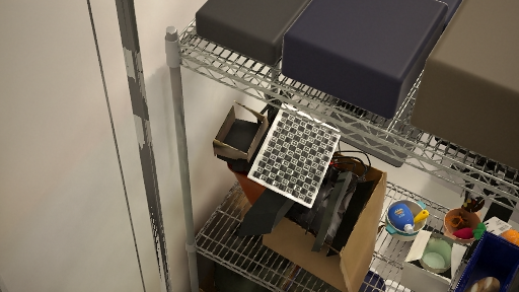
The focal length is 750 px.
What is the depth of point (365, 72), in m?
1.456
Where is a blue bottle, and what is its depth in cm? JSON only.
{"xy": [403, 222], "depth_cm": 229.4}
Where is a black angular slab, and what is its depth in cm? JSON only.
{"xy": [254, 224], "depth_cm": 209.9}
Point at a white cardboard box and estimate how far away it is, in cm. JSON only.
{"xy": [410, 276], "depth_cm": 218.2}
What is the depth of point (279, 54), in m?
1.604
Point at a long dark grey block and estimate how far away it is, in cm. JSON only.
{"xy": [343, 188], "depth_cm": 212.6}
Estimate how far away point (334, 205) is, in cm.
208.9
